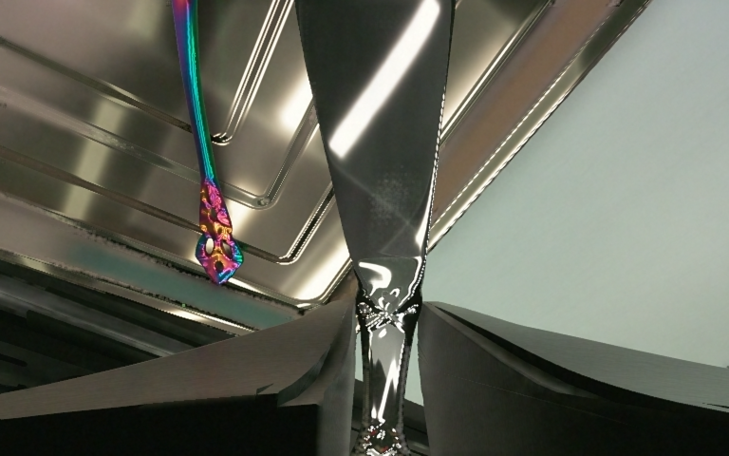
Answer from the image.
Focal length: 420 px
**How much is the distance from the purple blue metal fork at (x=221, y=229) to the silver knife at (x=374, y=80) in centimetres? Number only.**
13.7

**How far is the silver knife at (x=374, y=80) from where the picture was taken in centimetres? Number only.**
5.7

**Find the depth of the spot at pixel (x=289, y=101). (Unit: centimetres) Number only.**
14.8

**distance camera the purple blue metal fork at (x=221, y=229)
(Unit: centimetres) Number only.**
17.7

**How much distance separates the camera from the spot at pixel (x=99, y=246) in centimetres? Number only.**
18.4

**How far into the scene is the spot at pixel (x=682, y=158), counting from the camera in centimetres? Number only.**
16.4

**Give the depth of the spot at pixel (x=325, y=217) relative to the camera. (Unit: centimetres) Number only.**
17.9

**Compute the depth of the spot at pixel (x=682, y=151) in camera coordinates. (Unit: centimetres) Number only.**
16.2

